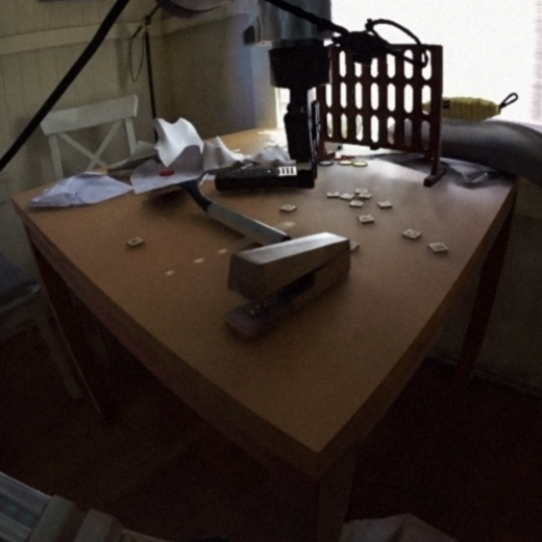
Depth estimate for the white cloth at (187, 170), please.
approximately 772 millimeters
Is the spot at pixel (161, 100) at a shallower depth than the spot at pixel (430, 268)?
no
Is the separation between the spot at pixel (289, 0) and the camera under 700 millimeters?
yes
